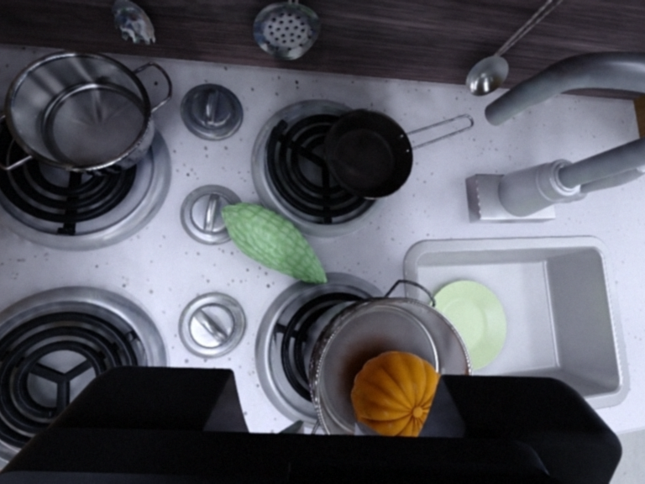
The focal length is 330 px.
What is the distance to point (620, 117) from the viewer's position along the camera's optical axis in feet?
1.252

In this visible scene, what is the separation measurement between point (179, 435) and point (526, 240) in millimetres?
372

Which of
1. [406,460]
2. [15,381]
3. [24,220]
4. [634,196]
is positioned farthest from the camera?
[634,196]

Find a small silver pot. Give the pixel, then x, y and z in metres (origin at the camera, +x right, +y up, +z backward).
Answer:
[48,97], at (-0.198, 0.104, -0.246)

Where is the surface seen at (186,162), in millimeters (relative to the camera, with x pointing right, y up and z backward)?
(-115, 67, -283)

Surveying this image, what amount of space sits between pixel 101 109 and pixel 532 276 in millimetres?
480

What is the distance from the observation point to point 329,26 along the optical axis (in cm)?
26.0

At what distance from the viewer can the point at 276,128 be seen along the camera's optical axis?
11.13 inches

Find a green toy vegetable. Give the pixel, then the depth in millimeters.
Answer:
[253,237], 247 millimeters

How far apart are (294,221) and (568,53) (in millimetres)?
299

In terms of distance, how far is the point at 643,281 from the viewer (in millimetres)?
357

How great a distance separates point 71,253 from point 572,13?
431 mm

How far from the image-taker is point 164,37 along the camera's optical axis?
0.875ft

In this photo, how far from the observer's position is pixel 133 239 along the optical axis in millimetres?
268

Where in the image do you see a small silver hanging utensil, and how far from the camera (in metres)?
(136, 29), 0.242 metres

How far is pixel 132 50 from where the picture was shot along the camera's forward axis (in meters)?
0.281

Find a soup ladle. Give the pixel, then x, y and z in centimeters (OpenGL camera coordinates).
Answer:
(494, 68), at (15.4, 15.5, -28.9)

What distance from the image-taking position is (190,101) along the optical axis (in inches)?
11.18

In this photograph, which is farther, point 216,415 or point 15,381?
point 15,381

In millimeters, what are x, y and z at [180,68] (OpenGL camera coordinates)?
(-124, 151, -292)

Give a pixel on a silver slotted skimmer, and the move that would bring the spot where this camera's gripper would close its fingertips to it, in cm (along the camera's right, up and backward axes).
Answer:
(313,20), offset (-0.9, 24.0, -8.9)

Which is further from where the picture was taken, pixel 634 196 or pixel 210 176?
pixel 634 196
